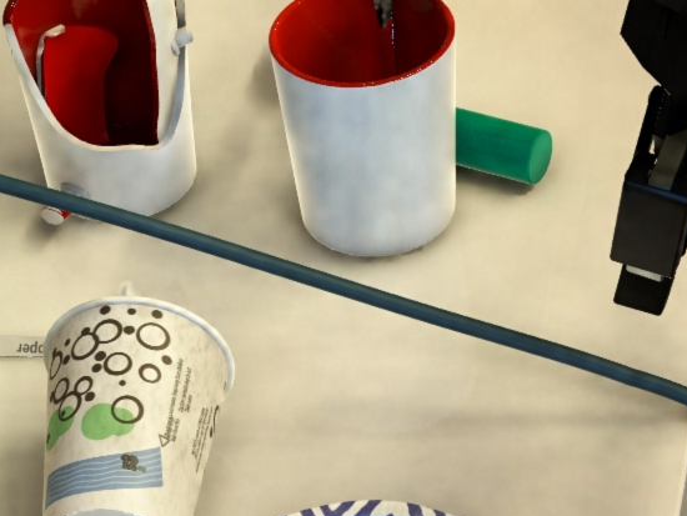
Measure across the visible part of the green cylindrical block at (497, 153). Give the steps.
True span ≈ 2.8 cm
Edges: (492, 174), (507, 120)
Apparent span = √((507 − 492)² + (174 − 120)²) = 56 px
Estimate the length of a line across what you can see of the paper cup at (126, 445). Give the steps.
True span ≈ 7.4 cm
Edges: (45, 445), (211, 446)
Apparent span = √((211 − 45)² + (446 − 445)²) = 166 px
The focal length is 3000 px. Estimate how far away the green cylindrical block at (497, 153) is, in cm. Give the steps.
Distance = focal length × true span / apparent span = 3000 × 2.8 / 56 = 150.0 cm
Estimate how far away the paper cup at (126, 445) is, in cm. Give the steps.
Distance = focal length × true span / apparent span = 3000 × 7.4 / 166 = 133.7 cm
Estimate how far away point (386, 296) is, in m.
1.37
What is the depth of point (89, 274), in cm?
150.2
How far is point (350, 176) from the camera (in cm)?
145.1
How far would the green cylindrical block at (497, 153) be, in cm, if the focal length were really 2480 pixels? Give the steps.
Distance = focal length × true span / apparent span = 2480 × 2.8 / 56 = 124.0 cm
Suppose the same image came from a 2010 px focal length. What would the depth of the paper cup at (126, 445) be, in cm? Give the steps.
Distance = focal length × true span / apparent span = 2010 × 7.4 / 166 = 89.6 cm
